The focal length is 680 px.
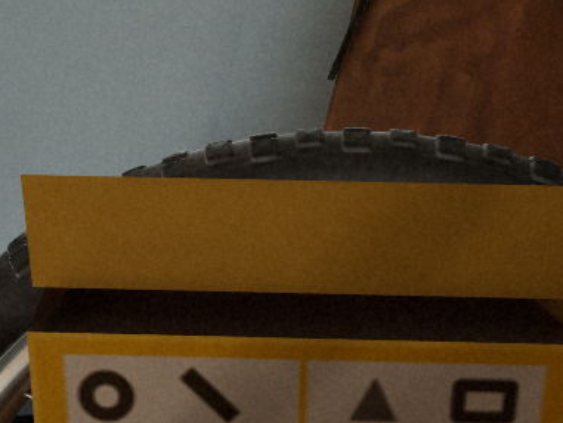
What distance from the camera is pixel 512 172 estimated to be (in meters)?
0.289

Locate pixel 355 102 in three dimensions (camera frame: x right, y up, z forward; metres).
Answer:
(0.047, 0.069, 0.447)

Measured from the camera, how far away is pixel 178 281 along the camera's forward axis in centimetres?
8.4

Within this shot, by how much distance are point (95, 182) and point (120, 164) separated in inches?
54.09

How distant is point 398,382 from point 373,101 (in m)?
0.373

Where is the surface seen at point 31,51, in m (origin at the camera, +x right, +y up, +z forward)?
(-0.570, 0.360, 1.583)

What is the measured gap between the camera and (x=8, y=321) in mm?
304

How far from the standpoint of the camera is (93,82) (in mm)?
1493

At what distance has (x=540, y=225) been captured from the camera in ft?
0.268

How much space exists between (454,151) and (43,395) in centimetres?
23.7

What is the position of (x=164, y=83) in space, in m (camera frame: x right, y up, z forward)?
(-0.240, 0.257, 1.419)

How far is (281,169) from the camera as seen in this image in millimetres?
298

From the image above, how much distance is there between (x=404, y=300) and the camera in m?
0.097

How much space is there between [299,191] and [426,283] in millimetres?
19

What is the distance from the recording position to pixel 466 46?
427mm

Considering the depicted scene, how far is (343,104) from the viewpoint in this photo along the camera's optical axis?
1.476ft
